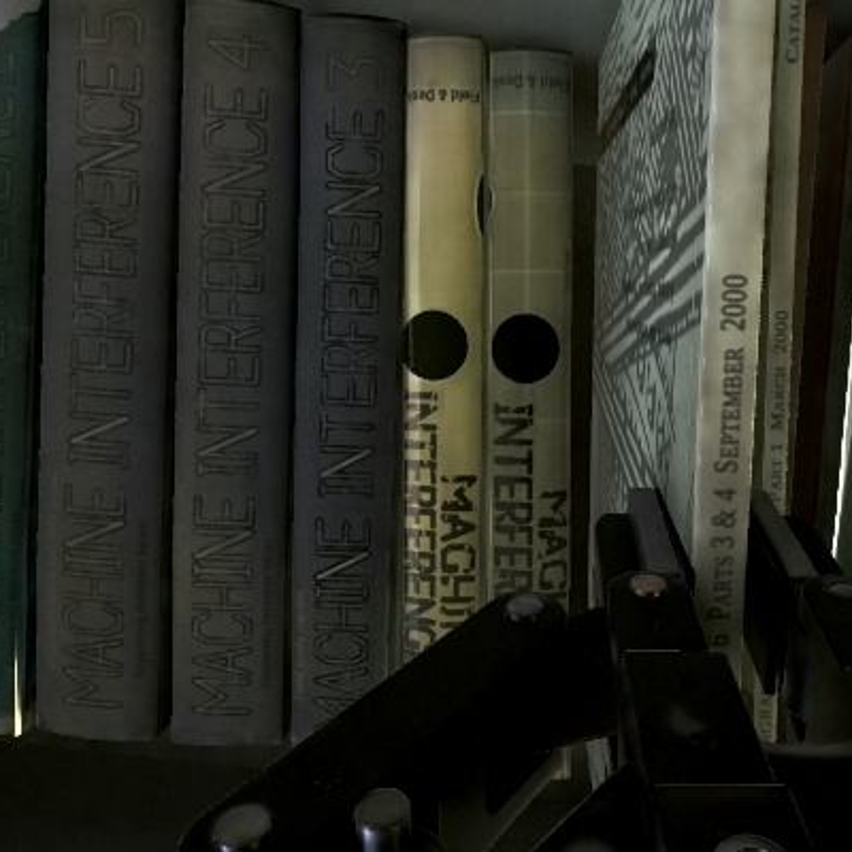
Query: If I want the fingers aimed exactly at the cream book seen at (537, 533), how do I shift them without going forward? In centimeters, please.
Result: 3.2cm left / 5.5cm down.
Query: In the wrist cam view, is the surface at (299, 354) up or down from where the gripper points, and by how much? In centimeters, please.
Result: 0.5cm up.
Query: For the next grasp on the surface at (299, 354), shift left or shift right?
Result: Left.
Query: Should the hand be moved left or right to match up with the surface at (510, 403)?
Result: Left.
Query: what is distance of the cream book seen at (537, 533) to the camera
In centimeters, please.
Result: 29.0cm.
Query: How far does the camera sit from the surface at (510, 403)? In centimeters, please.
Result: 28.5cm.
